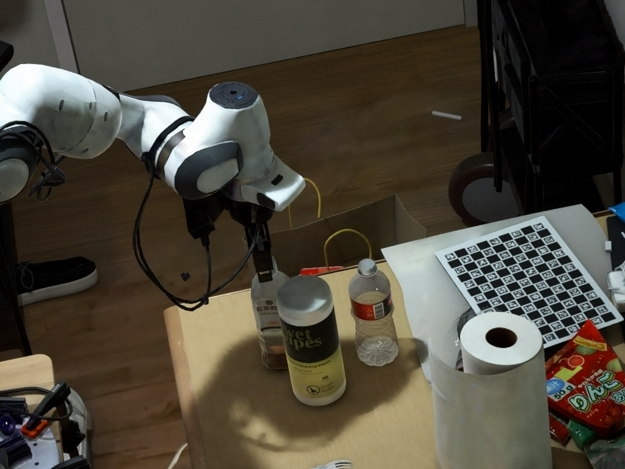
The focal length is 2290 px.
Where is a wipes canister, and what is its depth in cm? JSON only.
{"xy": [314, 368], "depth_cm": 352.5}
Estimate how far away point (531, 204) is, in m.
4.607
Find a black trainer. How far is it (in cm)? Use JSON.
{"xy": [74, 279], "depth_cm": 491.2}
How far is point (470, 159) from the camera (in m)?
4.823
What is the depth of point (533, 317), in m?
3.625
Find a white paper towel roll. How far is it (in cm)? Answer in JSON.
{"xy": [489, 422], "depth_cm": 329.2}
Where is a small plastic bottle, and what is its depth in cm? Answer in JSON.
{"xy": [369, 289], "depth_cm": 352.3}
